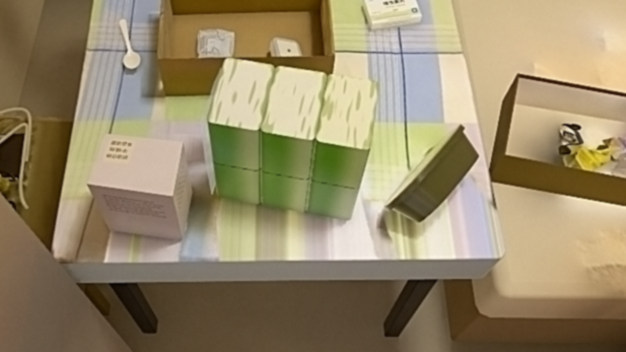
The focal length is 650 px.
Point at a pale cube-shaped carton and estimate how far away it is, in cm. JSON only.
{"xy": [135, 183], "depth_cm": 102.0}
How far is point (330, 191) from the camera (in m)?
1.095
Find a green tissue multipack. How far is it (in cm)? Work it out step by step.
Position in the image: (280, 115)
Opposite edges: (199, 120), (369, 152)
Size in pixels = √((369 - 199)² + (152 - 120)²) = 173 px
True size ≈ 27.1 cm
Depth = focal length · true size / size in pixels = 650 · 27.1 / 173 = 101.8 cm
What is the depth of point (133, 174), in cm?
102.9
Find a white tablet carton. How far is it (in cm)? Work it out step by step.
Position in the image: (407, 6)
Opposite edges: (366, 15), (418, 7)
Size in pixels = √((418 - 366)² + (15 - 7)²) = 53 px
True size ≈ 11.4 cm
Depth = focal length · true size / size in pixels = 650 · 11.4 / 53 = 139.8 cm
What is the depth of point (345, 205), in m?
1.128
